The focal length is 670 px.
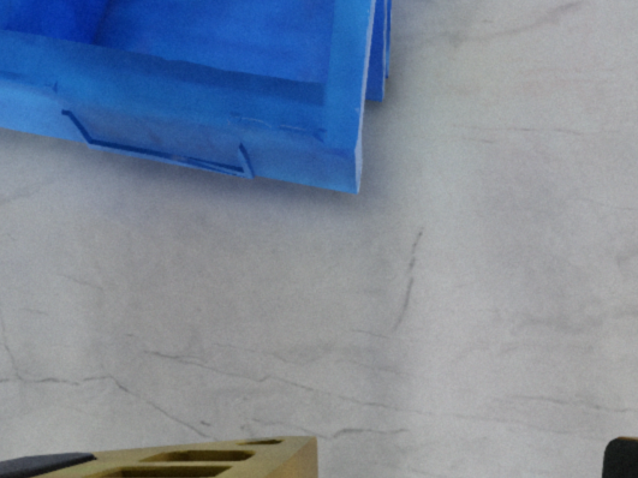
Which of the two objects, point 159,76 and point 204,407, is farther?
point 204,407

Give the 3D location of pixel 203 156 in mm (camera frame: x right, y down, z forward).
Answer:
(-44, -31, 264)

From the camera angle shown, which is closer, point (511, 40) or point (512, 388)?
point (512, 388)

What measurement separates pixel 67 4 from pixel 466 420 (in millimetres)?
239

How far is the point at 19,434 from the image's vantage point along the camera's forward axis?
261 mm

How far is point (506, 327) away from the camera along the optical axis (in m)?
0.26

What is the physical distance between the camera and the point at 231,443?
0.08 meters

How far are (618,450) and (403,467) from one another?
16.6 cm

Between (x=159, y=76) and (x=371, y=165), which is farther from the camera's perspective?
(x=371, y=165)

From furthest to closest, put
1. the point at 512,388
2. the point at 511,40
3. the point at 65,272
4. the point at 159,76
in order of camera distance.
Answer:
the point at 511,40
the point at 65,272
the point at 512,388
the point at 159,76

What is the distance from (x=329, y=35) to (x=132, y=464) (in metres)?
0.28

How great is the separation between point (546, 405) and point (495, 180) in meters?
0.10

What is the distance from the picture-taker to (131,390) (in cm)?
26.4

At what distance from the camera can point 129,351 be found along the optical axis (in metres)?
0.27

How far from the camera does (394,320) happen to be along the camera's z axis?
0.872ft

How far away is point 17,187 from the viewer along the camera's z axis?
0.986 feet

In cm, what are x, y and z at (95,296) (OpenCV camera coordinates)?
(-9.0, 2.3, 27.9)

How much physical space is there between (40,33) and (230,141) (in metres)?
0.10

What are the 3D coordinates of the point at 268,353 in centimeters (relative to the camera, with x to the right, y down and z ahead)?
(-2.0, 4.5, 26.5)

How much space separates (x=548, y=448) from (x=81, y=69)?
21.4 cm

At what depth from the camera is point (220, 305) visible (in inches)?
10.77

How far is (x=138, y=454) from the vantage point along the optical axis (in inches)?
2.84

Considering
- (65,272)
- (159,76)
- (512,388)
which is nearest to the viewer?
(159,76)
